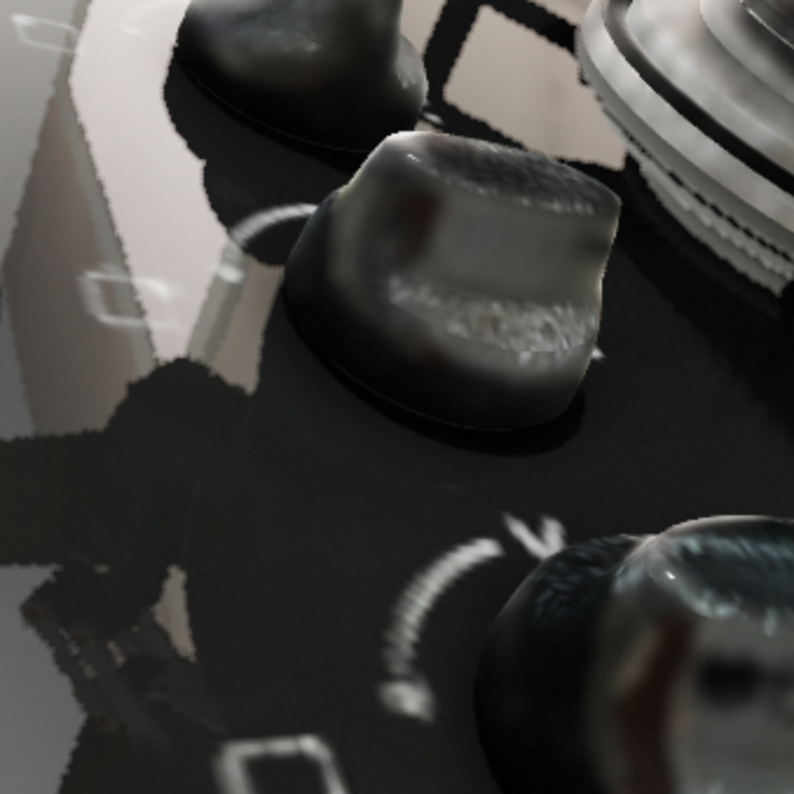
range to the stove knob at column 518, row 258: 15 centimeters
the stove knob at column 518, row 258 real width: 4 centimeters
